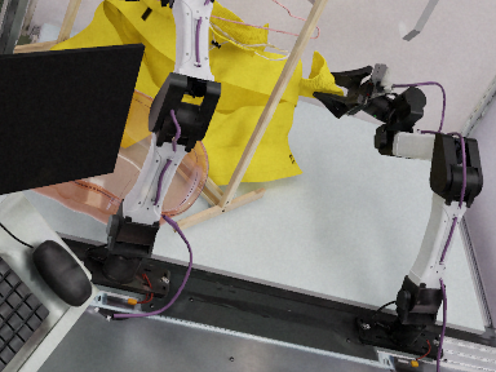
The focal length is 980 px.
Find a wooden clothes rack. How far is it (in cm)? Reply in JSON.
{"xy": [216, 194], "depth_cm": 214.4}
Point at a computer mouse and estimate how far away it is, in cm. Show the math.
Position in the image: (62, 274)
Edges: (36, 246), (87, 298)
Span in pixels = sqrt((87 - 36)**2 + (298 - 246)**2) = 73 px
Real span ~ 10.1 cm
Depth = focal length * real span / span in pixels = 980 * 10.1 / 73 = 135.6 cm
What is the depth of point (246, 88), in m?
2.158
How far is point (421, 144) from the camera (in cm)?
207.3
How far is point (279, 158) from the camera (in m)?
2.270
